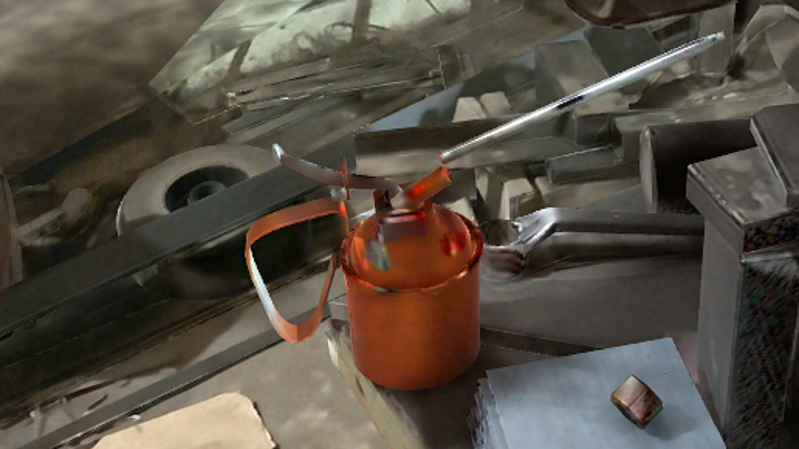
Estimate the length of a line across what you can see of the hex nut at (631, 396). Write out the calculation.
True size ≈ 2.2 cm
Opposite edges: (619, 384), (654, 419)
Size in pixels = sqrt((654 - 619)^2 + (419 - 384)^2) = 49 px
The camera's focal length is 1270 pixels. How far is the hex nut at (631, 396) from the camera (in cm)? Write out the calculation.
Depth = focal length * true size / size in pixels = 1270 * 2.2 / 49 = 57.0 cm
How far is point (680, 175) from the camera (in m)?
0.708
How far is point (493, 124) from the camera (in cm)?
175.5
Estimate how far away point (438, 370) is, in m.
0.658
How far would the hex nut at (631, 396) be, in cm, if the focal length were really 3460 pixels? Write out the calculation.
Depth = focal length * true size / size in pixels = 3460 * 2.2 / 49 = 155.3 cm
